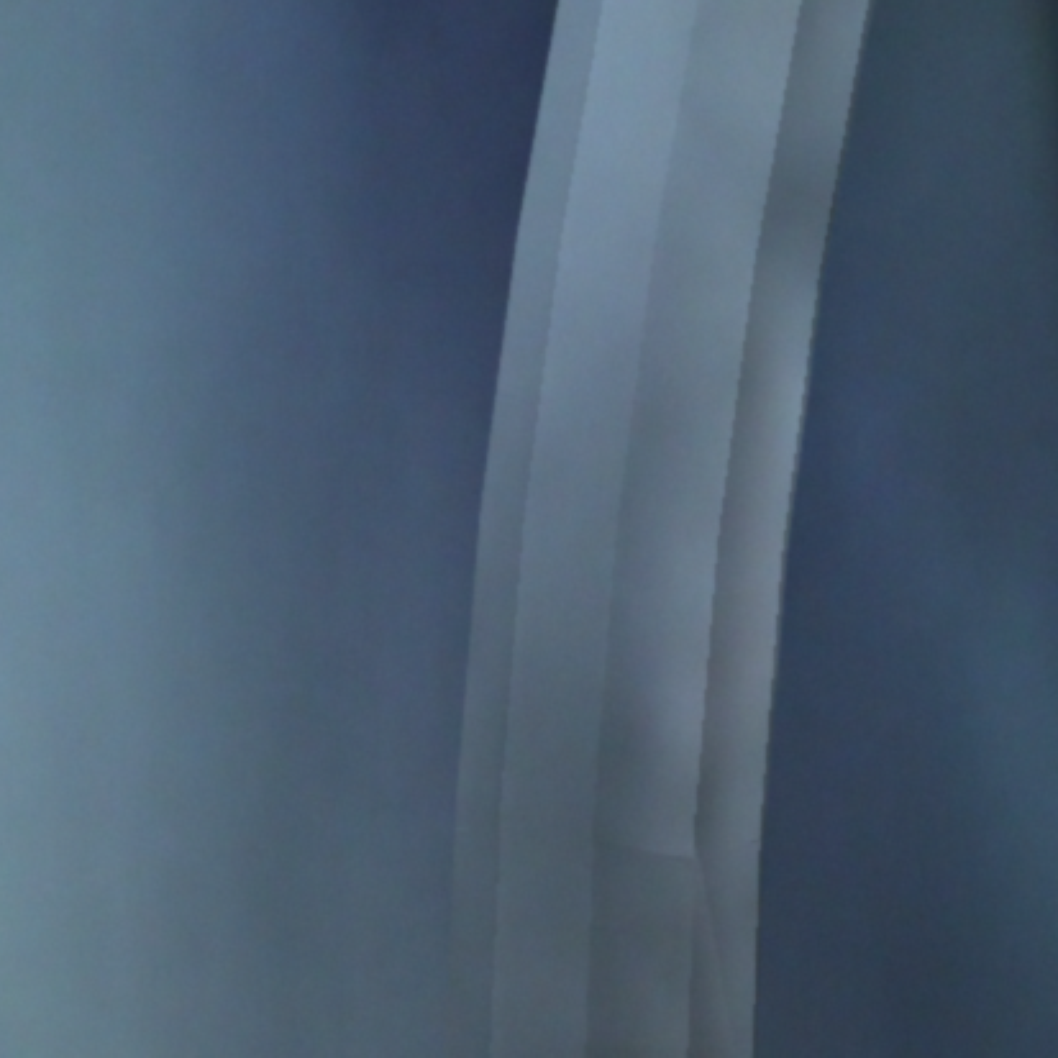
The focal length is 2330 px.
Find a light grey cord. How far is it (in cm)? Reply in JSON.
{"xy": [675, 124], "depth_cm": 8.6}
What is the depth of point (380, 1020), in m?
0.144
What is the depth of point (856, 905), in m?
0.138
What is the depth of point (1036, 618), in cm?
13.7
